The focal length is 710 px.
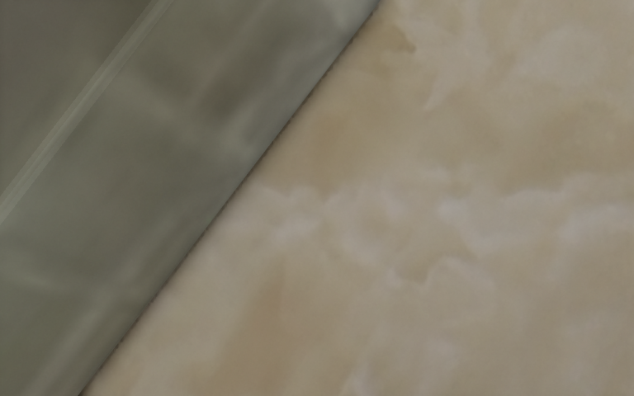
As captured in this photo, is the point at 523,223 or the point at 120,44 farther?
the point at 523,223

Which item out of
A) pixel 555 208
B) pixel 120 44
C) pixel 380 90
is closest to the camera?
pixel 120 44

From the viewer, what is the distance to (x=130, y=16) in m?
0.181

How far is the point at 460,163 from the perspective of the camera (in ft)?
0.732

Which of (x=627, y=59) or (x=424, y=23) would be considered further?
(x=424, y=23)

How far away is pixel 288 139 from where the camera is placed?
9.78 inches

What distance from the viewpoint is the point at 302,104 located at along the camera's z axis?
0.251 m

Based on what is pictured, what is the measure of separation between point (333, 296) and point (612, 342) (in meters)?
0.082

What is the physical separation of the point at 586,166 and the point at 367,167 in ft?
0.222

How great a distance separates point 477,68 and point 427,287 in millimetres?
74

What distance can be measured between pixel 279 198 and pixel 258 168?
0.047 feet

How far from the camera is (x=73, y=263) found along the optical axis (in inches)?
8.20

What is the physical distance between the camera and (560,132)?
21.5 cm

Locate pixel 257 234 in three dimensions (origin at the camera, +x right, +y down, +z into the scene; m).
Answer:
(-0.020, 0.013, 0.242)

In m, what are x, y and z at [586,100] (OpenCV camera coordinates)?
(0.082, -0.030, 0.215)

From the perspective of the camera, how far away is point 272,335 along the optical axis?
0.751ft

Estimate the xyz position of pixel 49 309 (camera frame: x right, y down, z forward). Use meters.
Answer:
(-0.080, 0.033, 0.211)

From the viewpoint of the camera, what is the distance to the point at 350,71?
0.812 ft

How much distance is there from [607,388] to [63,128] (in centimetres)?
15.8

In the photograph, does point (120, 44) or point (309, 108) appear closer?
point (120, 44)

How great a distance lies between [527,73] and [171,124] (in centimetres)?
11.2

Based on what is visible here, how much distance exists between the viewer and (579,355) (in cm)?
19.5

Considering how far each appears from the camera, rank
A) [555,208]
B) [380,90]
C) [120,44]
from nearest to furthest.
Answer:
[120,44] < [555,208] < [380,90]
